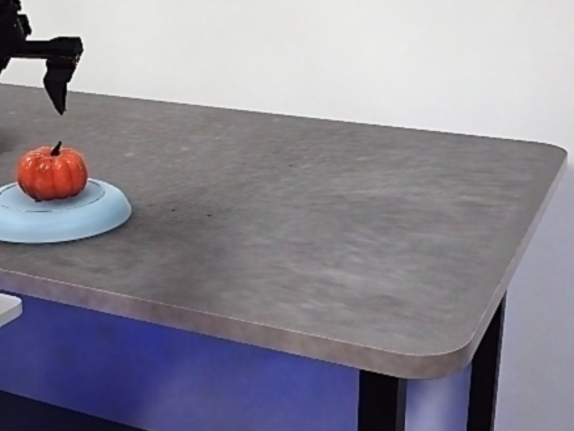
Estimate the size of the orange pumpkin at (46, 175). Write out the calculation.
Real span ≈ 8.4 cm
Opposite edges: (18, 185), (85, 162)
Span in pixels = sqrt((85 - 18)^2 + (185 - 162)^2) = 71 px
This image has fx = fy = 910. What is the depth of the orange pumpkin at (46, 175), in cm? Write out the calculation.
Depth = focal length * real span / span in pixels = 910 * 8.4 / 71 = 107.7 cm
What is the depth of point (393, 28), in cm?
151.6
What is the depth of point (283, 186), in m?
1.252
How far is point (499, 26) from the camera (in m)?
1.444
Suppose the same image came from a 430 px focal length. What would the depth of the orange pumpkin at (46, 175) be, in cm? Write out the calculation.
Depth = focal length * real span / span in pixels = 430 * 8.4 / 71 = 50.9 cm
